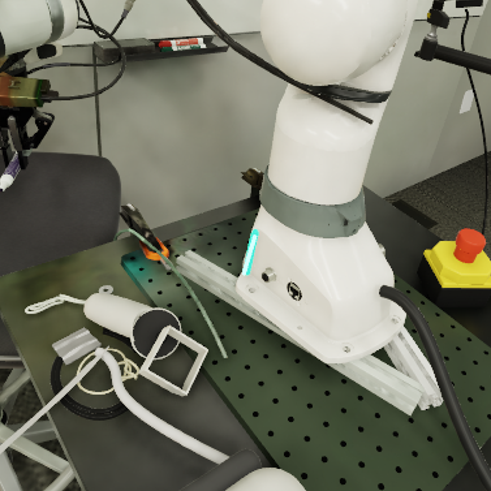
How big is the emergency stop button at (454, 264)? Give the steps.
Real size ~ 10.3 cm
Endpoints: (442, 241), (477, 307)
Size in pixels = sqrt((477 - 442)**2 + (307 - 241)**2) = 75 px
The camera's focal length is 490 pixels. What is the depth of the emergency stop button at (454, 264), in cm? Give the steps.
Distance = focal length * real size / size in pixels = 490 * 10.3 / 75 = 67.3 cm
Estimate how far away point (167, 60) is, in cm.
127.3
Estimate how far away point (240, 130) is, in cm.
158.1
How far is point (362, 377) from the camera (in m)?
0.541
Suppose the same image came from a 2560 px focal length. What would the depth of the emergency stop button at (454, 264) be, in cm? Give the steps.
Distance = focal length * real size / size in pixels = 2560 * 10.3 / 75 = 351.6 cm
